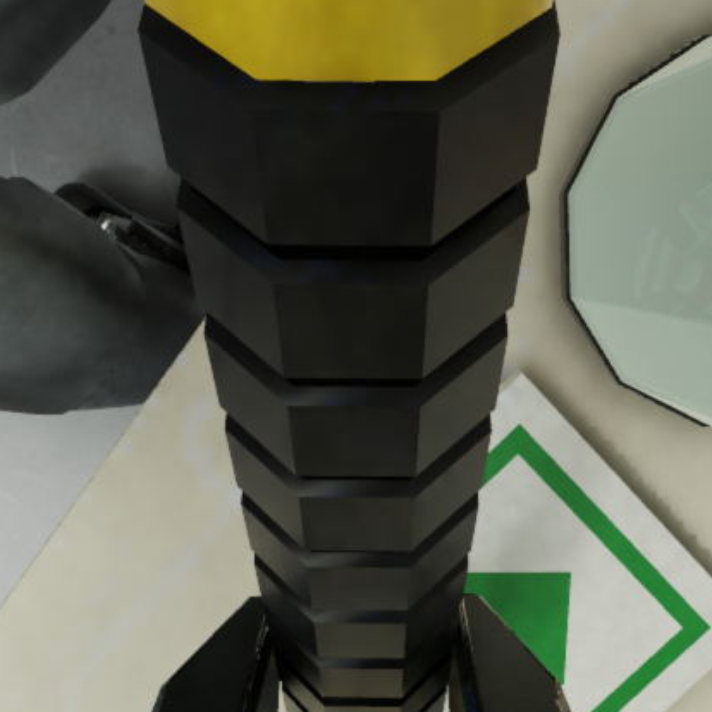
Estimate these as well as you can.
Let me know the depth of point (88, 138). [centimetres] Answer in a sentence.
In camera coordinates, point (88, 138) has a depth of 103.2 cm.
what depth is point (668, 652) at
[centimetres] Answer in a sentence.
The range from the camera to point (668, 652) is 28.0 cm.
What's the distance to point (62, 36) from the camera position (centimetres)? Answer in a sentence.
The range from the camera to point (62, 36) is 33.6 cm.
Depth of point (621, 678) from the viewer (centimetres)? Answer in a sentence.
The z-distance from the camera to point (621, 678) is 28.0 cm.
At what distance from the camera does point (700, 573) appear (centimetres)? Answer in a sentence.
From the look of it, point (700, 573) is 27.8 cm from the camera.
